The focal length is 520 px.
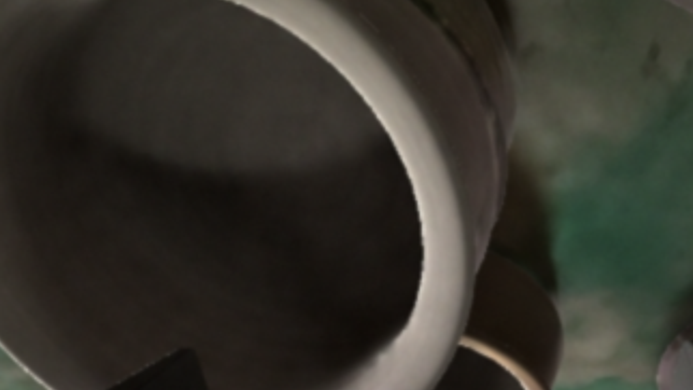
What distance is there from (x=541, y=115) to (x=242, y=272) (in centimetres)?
19.3

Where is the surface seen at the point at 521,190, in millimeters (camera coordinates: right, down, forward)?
(119, -3, 331)

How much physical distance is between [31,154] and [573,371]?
1.272 ft

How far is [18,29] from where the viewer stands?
16.1 cm

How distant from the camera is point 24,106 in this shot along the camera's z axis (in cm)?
19.6

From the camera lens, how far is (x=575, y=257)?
1.127 feet

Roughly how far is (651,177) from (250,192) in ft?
0.785

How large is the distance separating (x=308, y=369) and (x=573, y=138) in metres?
0.206

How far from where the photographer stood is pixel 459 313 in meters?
0.147

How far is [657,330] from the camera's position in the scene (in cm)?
35.1

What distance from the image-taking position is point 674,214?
30.6cm

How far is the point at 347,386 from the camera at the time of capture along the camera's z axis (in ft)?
0.624

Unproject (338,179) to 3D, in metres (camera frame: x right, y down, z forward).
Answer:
(0.000, -0.006, 0.253)

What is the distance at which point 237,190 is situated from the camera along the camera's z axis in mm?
267

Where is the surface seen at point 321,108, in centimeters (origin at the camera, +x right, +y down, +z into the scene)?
(-0.8, -3.7, 24.1)

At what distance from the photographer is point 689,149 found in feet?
0.930

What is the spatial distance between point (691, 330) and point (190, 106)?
356 millimetres
